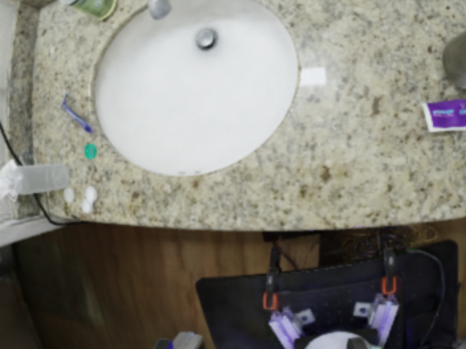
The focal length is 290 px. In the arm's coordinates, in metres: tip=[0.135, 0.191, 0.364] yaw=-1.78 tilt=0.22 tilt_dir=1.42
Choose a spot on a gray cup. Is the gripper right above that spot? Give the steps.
Gray cup: at (456, 58)
Where the gripper would land: (302, 207)
Offset right in the image ≈ 0.226 m
Offset up in the image ≈ 0.223 m
Image right, in the arm's axes = (cos(yaw), sin(yaw)) = (cos(-1.78), sin(-1.78)) = (-0.208, -0.978)
Image up, in the arm's axes = (-sin(yaw), cos(yaw)) = (0.978, -0.208)
Move = offset right × image right + offset up × image up = 0.226 × (-0.208, -0.978) + 0.223 × (0.978, -0.208) = (0.171, -0.267) m
New position = tip + move = (0.135, 0.191) + (0.171, -0.267) = (0.306, -0.076) m
Length of the move = √(0.171² + (-0.267)²) = 0.317 m
Lined up (within 0.02 m)? 0.317 ≥ 0.02, so no
